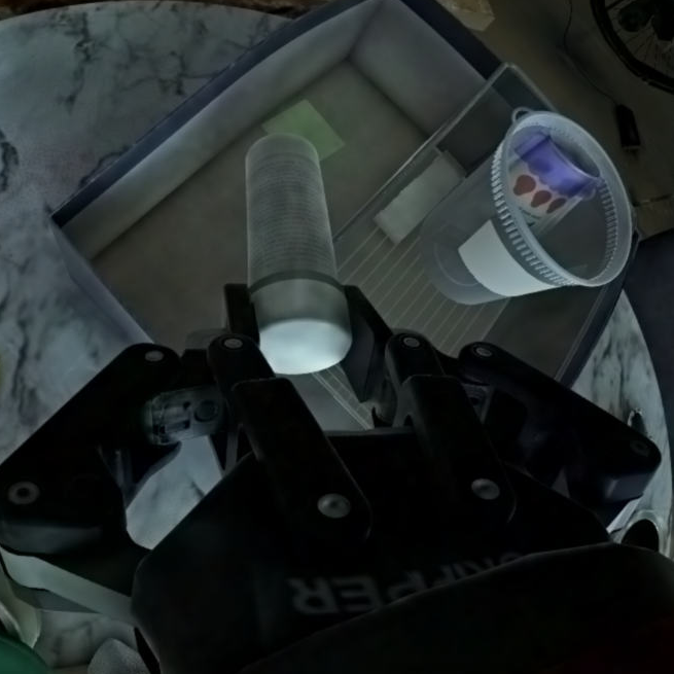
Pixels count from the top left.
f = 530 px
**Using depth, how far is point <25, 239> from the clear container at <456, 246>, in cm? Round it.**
approximately 30 cm

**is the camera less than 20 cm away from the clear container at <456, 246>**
no

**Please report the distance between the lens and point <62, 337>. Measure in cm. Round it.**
approximately 32 cm

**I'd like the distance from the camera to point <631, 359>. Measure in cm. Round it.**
approximately 51 cm

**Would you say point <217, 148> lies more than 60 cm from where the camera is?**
no

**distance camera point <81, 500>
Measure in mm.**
approximately 70 mm

